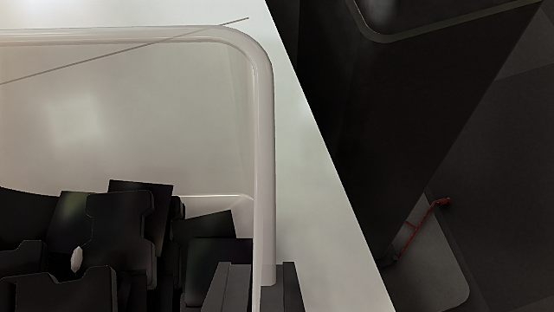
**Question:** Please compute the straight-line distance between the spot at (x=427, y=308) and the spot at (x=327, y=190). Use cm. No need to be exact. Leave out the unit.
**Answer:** 76

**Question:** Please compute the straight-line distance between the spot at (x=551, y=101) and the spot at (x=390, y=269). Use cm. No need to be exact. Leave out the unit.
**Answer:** 60

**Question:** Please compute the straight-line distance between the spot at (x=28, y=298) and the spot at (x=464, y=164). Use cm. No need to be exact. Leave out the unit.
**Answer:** 109

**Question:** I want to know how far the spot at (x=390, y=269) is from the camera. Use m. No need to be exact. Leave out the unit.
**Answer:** 1.09

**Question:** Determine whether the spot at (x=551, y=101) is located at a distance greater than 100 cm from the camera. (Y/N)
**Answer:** Y.

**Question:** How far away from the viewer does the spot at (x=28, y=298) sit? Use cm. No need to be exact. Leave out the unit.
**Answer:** 29

